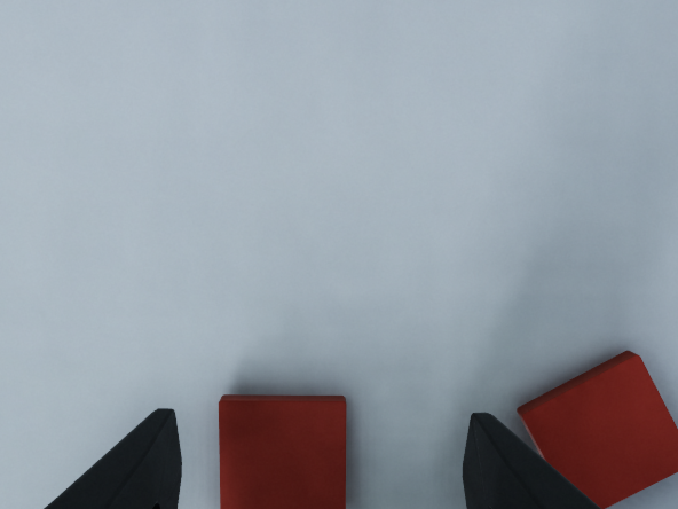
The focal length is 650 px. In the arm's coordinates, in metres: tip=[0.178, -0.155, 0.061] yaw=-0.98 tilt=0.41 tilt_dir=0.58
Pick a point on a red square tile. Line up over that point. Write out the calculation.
Red square tile: at (281, 459)
Going straight down, the gripper lands at: (320, 391)
Offset right in the picture ≈ -0.008 m
Offset up in the picture ≈ -0.013 m
Picture right, in the arm's axes = (cos(yaw), sin(yaw)) = (cos(-0.98), sin(-0.98)) = (0.557, -0.830)
Picture up, in the arm's axes = (-sin(yaw), cos(yaw)) = (0.830, 0.557)
Move = offset right × picture right + offset up × picture up = -0.008 × (0.557, -0.830) + (-0.013) × (0.830, 0.557) = (-0.015, -0.001) m
Goal = tip + move = (0.178, -0.155) + (-0.015, -0.001) = (0.163, -0.156) m
Distance to move = √((-0.015)² + (-0.001)²) = 0.015 m
Lined up before moving (within 0.02 m)? 0.015 < 0.02, so yes
